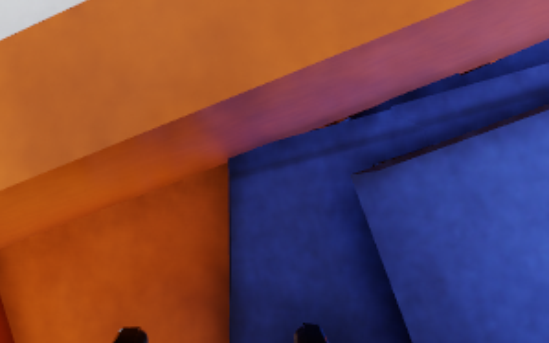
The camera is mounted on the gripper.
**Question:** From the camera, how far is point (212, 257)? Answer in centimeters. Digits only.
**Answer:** 16.9

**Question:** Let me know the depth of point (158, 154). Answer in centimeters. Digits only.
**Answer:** 11.9

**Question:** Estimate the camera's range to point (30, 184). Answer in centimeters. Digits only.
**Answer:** 10.3

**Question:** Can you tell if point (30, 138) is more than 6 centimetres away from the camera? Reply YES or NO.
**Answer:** YES.

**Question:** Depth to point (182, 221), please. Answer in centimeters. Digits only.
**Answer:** 17.1

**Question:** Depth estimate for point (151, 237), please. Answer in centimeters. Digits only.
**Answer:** 17.3

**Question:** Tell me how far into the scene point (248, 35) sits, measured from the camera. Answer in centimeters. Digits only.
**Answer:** 9.2

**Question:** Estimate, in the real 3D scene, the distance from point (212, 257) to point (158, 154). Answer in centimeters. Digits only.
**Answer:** 5.6

